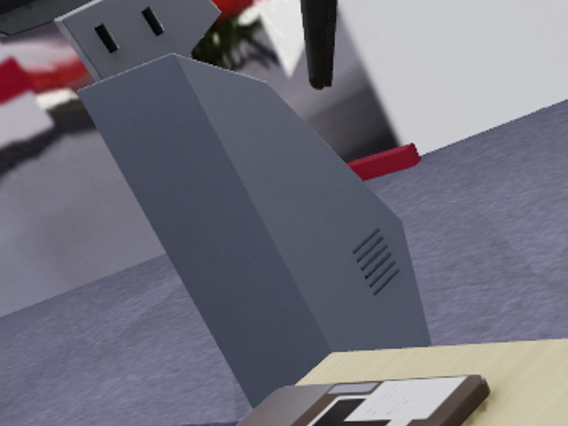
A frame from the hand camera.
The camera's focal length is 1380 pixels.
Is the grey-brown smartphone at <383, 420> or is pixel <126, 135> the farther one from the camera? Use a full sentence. As for the grey-brown smartphone at <383, 420> and pixel <126, 135>, the farther away is pixel <126, 135>.
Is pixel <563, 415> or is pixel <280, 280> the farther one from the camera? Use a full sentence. As for pixel <563, 415> and pixel <280, 280>, the farther away is pixel <280, 280>.
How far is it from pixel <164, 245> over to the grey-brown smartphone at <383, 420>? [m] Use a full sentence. A string stretched from pixel <164, 245> to the grey-brown smartphone at <383, 420> would measure 1.18 m.
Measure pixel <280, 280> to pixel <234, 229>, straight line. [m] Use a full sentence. A straight line from pixel <280, 280> to pixel <234, 229> would be 0.09 m long.
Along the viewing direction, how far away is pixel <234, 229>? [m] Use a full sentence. In this image, the depth of pixel <234, 229> is roughly 1.76 m.
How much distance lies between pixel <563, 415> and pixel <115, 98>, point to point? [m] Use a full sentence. distance from pixel <563, 415> to pixel <115, 98> is roughly 1.21 m
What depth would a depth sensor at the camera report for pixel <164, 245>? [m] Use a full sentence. The z-distance from the camera to pixel <164, 245> is 1.85 m.
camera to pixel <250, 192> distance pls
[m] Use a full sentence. The range from the camera to pixel <250, 192> is 1.72 m.
